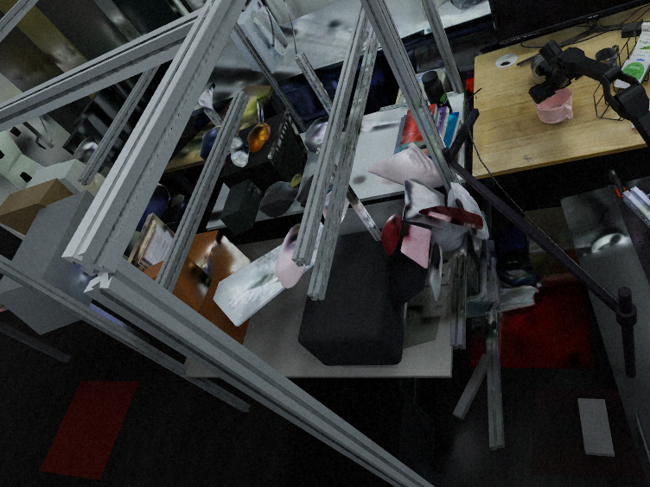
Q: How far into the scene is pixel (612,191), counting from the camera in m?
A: 1.65
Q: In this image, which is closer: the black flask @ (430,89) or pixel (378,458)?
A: pixel (378,458)
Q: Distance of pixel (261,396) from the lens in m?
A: 0.74
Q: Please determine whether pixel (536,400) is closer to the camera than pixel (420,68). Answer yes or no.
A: Yes
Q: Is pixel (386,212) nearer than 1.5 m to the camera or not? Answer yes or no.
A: No
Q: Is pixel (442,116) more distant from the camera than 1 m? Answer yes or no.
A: Yes
